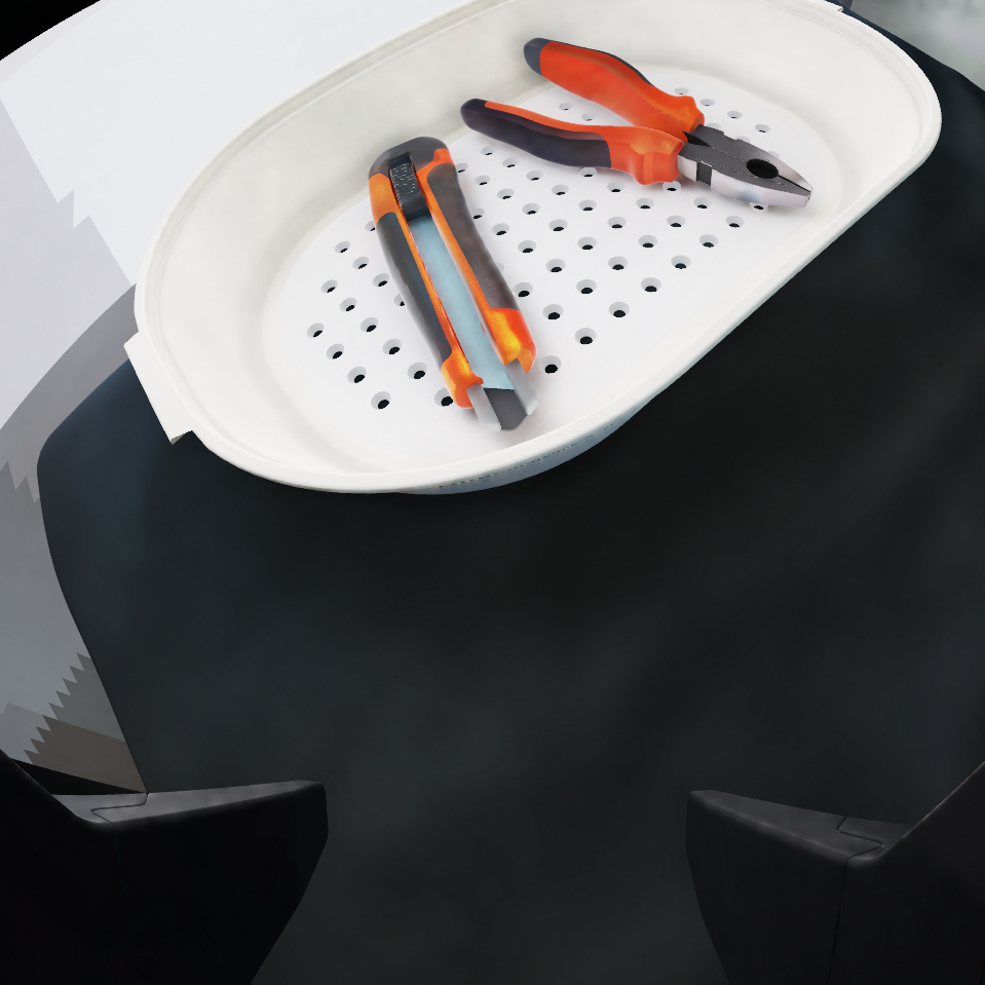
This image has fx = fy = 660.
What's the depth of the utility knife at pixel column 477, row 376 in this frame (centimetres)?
I'd say 19.1 cm.
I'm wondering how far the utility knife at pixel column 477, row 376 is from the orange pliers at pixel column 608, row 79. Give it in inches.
6.4 in
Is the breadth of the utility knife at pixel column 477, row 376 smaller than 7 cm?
Yes.
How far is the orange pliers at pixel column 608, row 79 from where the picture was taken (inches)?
Somewhere near 9.7 in.
